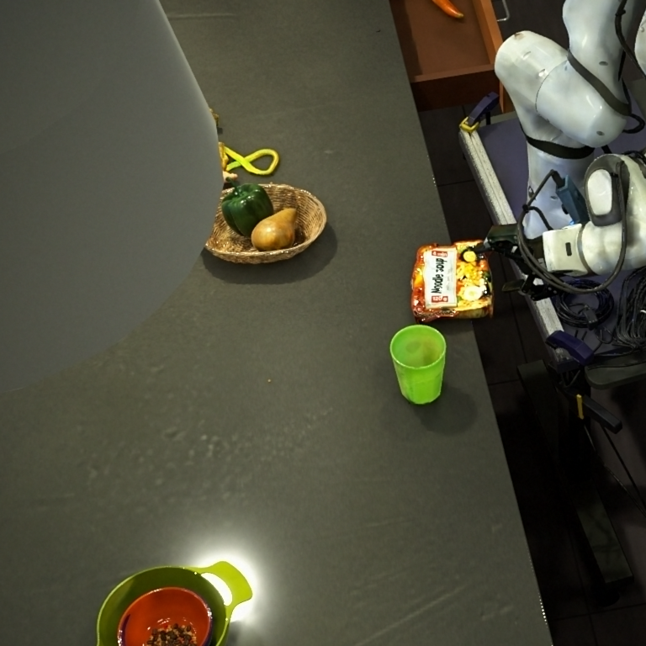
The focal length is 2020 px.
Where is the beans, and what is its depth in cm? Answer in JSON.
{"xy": [162, 634], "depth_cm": 292.9}
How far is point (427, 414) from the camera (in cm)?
320.0
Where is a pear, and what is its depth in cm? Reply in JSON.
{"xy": [268, 229], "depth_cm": 335.7}
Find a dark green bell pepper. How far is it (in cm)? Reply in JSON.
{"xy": [258, 206], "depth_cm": 338.6}
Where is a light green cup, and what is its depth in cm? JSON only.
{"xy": [406, 347], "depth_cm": 319.6}
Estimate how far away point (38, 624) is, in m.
2.99
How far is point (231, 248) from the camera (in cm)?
343.0
